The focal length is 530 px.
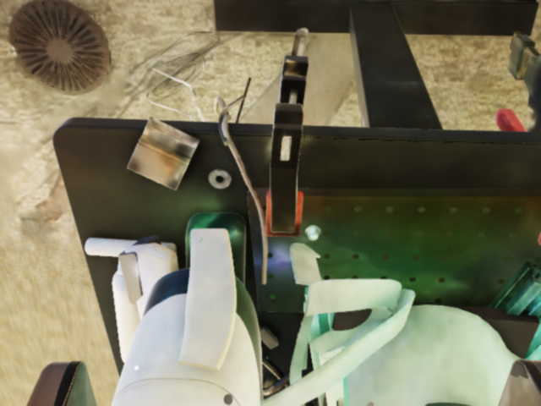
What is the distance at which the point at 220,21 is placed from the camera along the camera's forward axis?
103.8 centimetres

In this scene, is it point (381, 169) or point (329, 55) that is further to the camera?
point (329, 55)

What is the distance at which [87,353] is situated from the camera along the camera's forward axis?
1752 mm

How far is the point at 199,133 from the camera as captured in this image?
1.385ft

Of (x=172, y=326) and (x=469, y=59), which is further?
(x=469, y=59)

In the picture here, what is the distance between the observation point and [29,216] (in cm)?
143.8

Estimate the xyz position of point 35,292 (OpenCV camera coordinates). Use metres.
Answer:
(-0.718, 0.272, 1.606)

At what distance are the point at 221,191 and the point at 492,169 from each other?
0.728 feet

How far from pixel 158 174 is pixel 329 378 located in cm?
20.4

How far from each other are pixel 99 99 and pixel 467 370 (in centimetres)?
105.3

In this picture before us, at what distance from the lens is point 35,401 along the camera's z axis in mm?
81

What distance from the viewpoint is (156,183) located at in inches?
17.83

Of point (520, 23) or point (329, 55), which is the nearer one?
point (520, 23)

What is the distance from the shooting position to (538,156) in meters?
0.409

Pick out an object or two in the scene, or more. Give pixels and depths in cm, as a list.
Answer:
- washer [219, 172]: 43.8 cm
- metal bracket [161, 149]: 41.8 cm
- cord [264, 281]: 47.7 cm

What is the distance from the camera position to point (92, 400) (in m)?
0.094

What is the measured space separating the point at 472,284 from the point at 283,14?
72.0 centimetres

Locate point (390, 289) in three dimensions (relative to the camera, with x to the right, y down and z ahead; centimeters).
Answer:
(9.2, 6.6, 40.4)
